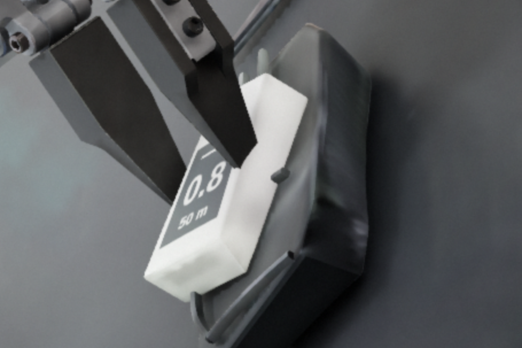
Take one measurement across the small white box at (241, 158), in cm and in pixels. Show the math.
Actual span: about 6.4 cm
Edge pixels: (183, 301), (275, 78)
Apparent span = sqrt((275 - 183)^2 + (301 - 78)^2) = 241 px
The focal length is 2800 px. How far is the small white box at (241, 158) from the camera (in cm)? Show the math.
Depth = focal length * actual span / apparent span = 2800 * 6.4 / 241 = 74.4 cm
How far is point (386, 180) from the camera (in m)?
0.737
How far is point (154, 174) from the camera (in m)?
0.763
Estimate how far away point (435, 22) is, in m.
0.764
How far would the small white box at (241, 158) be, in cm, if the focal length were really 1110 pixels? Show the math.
Depth = focal length * actual span / apparent span = 1110 * 6.4 / 241 = 29.5 cm
